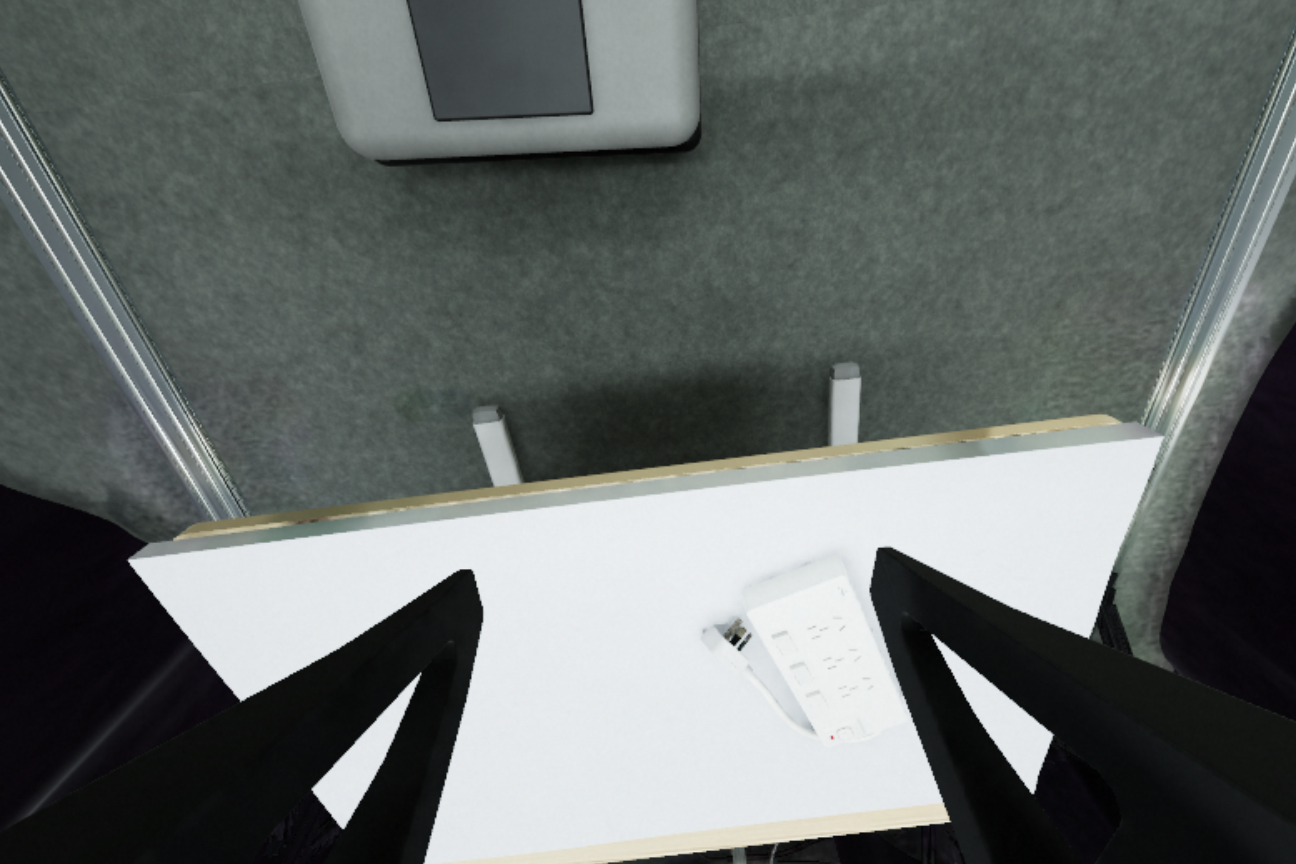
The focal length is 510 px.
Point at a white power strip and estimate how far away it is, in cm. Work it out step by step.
Pixel: (817, 650)
Edge pixels: (782, 674), (872, 635)
Span in pixels = √((872 − 782)² + (674 − 635)²) = 98 px
True span ≈ 8.7 cm
Distance from the camera = focal length × true span / span in pixels = 510 × 8.7 / 98 = 45.3 cm
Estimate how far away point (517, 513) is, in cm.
39.2
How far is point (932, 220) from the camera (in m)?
0.92
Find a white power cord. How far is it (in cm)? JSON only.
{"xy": [717, 645], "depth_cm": 43.0}
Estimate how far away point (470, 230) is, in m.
0.89
